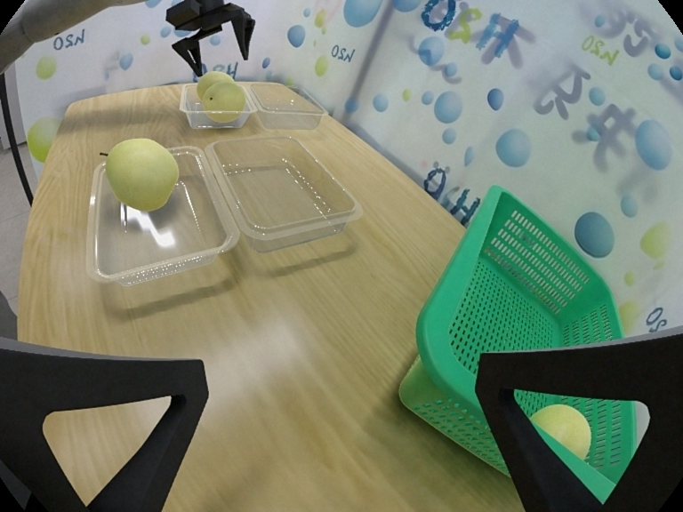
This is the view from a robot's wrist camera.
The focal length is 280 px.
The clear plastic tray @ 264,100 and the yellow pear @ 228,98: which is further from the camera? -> clear plastic tray
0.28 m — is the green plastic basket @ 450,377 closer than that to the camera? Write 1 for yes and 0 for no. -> 1
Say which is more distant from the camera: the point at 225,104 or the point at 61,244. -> point at 225,104
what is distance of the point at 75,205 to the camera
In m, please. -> 0.220
